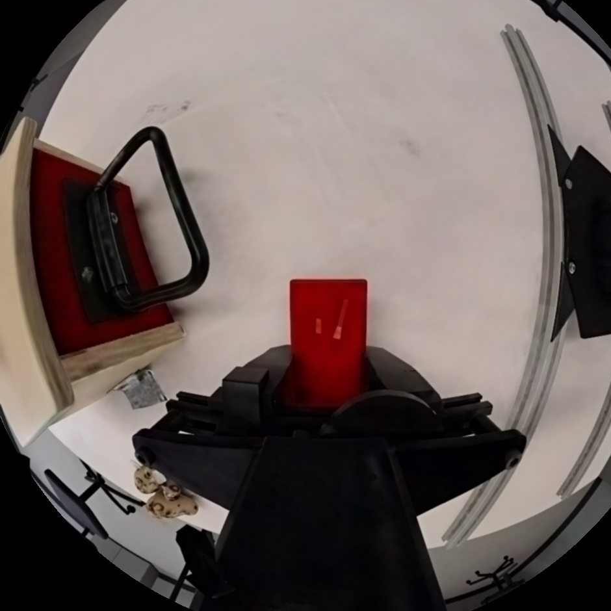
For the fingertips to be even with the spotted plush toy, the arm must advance 1.6 cm.
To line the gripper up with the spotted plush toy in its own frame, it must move 14.0 cm down.
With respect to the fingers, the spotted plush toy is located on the left.
